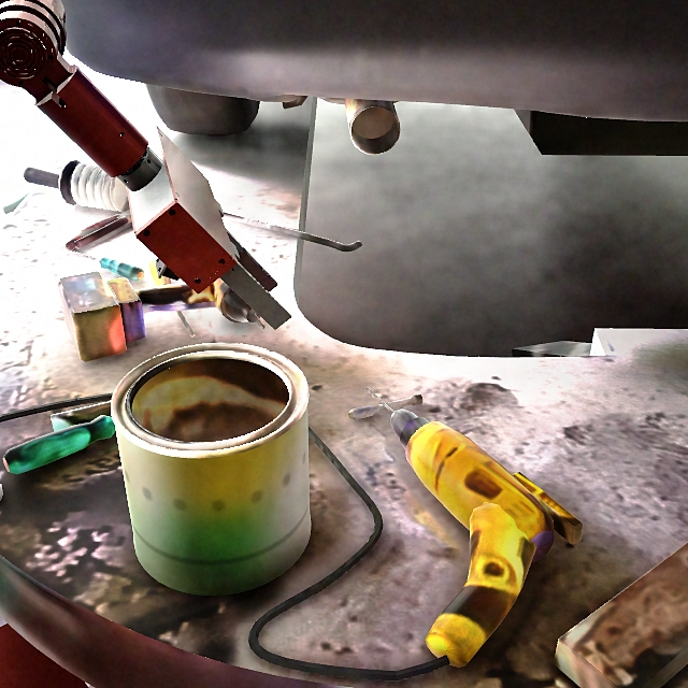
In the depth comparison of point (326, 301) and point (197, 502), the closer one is point (197, 502).
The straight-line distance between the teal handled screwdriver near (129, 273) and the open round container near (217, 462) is 62.8 cm.
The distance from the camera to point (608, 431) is 89.5 cm.
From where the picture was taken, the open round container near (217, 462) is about 62.3 cm away.
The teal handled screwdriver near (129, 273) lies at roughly 118.3 cm from the camera.
